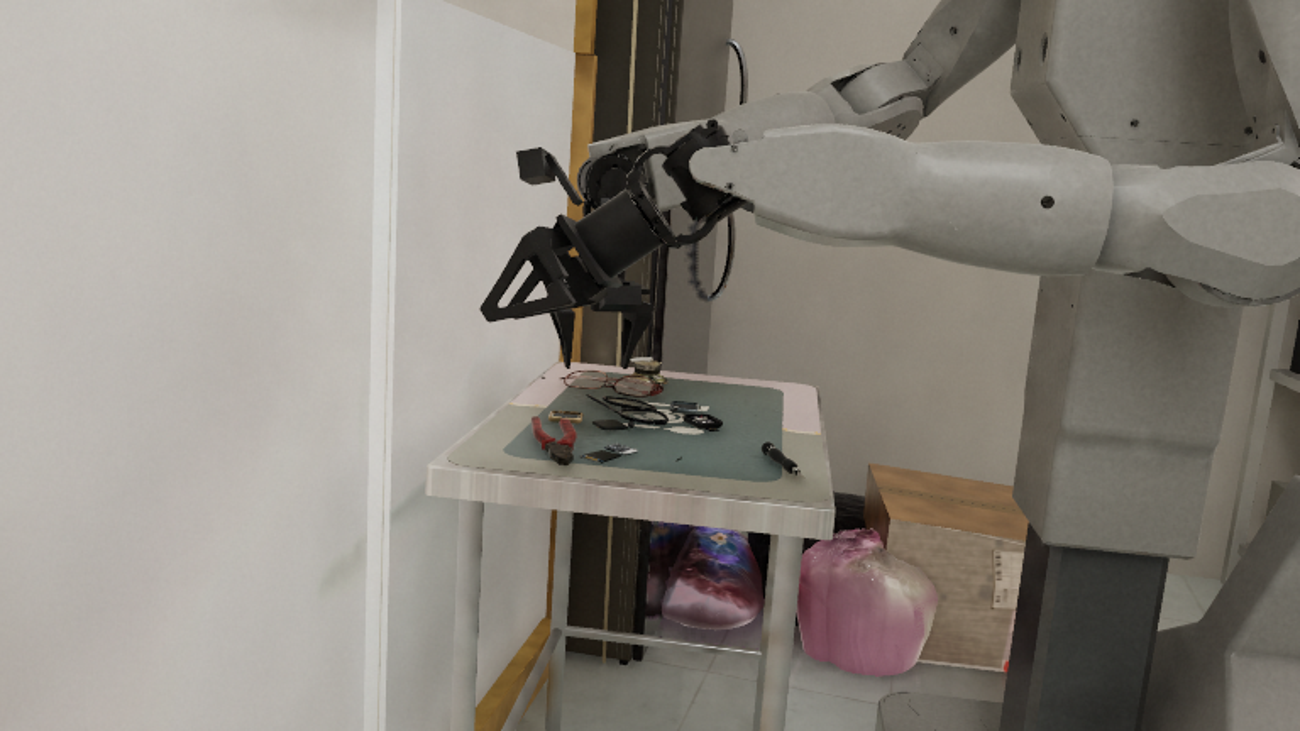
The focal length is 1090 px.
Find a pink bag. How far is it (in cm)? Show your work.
Location: (882, 613)
Edges: (860, 673), (874, 530)
Apparent size = sqrt((874 - 860)^2 + (673 - 530)^2) = 144 px
Actual size: about 28.6 cm
Distance = focal length * actual size / apparent size = 1090 * 28.6 / 144 = 216.5 cm
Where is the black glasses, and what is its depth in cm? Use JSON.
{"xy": [644, 410], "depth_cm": 140.7}
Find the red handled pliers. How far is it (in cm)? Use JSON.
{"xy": [547, 442], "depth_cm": 122.1}
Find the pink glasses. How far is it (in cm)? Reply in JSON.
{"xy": [637, 383], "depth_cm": 152.9}
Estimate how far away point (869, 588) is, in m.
2.030
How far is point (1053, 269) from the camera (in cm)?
87.7
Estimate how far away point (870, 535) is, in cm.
220.1
